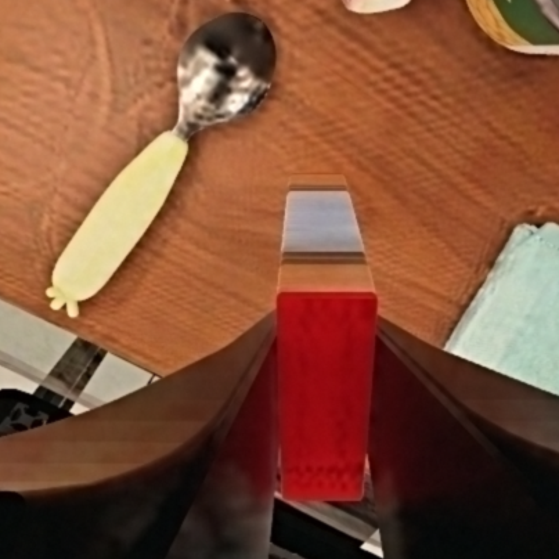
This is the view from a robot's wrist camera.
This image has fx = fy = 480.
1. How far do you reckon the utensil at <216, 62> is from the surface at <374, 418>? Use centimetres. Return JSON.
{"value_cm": 13}
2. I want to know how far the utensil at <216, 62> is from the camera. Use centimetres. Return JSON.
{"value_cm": 17}
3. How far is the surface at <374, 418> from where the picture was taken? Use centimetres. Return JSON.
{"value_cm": 9}
